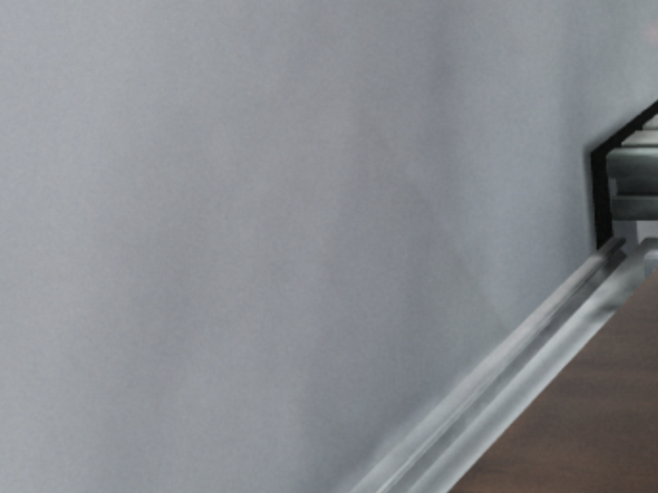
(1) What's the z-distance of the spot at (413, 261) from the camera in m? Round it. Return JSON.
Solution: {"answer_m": 0.57}
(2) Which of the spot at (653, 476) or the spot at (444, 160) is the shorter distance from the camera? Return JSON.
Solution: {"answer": "spot at (653, 476)"}
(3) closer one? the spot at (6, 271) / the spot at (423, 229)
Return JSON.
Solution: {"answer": "spot at (6, 271)"}
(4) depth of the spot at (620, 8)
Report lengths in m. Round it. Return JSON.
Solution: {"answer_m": 0.74}
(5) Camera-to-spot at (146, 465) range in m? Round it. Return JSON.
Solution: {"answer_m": 0.43}
